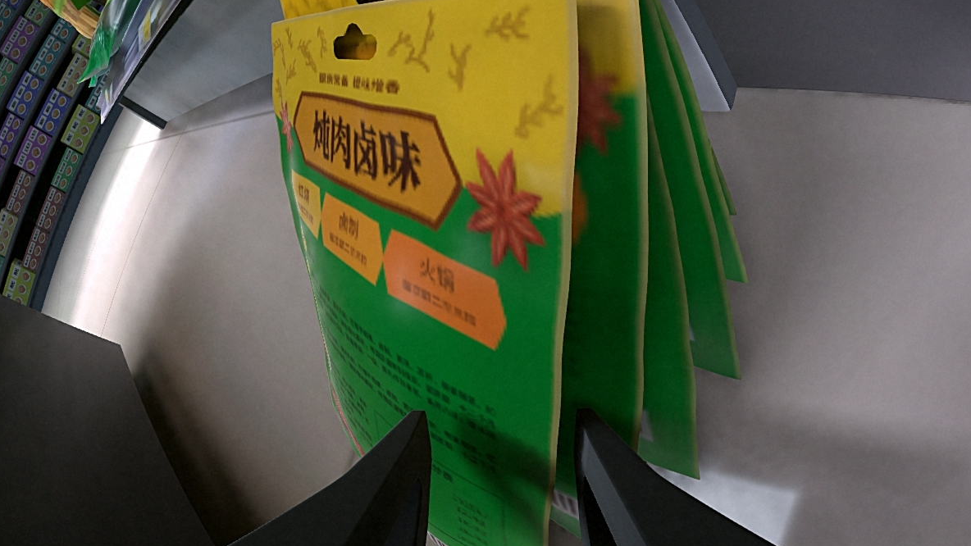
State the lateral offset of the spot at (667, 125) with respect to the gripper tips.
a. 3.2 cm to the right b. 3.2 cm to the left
a
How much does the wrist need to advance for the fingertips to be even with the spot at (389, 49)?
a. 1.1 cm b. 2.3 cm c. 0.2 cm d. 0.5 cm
b
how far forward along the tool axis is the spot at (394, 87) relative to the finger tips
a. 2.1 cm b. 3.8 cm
a
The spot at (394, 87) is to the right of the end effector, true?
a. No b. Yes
a
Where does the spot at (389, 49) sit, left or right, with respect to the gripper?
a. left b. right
a
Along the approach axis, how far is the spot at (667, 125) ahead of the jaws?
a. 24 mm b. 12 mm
b
